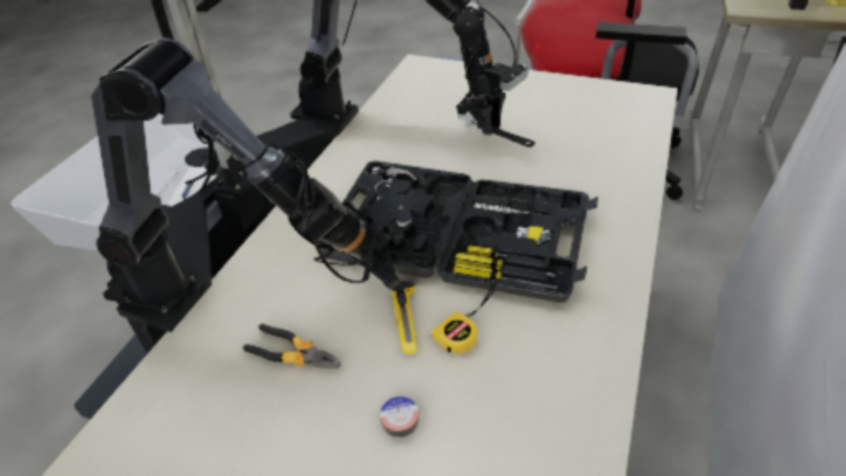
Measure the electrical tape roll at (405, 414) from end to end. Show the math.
Actual size ~ 5.4 cm
Edge pixels: (399, 396), (399, 437)
Size in the image = 437 - 396 = 41 px
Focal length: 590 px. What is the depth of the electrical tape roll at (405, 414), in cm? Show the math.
Depth = focal length * actual size / size in the image = 590 * 5.4 / 41 = 77.7 cm
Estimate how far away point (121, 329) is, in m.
1.926
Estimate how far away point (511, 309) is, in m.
0.933
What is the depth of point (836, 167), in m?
1.106
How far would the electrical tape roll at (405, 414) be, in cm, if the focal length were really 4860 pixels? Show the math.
Depth = focal length * actual size / size in the image = 4860 * 5.4 / 41 = 640.1 cm
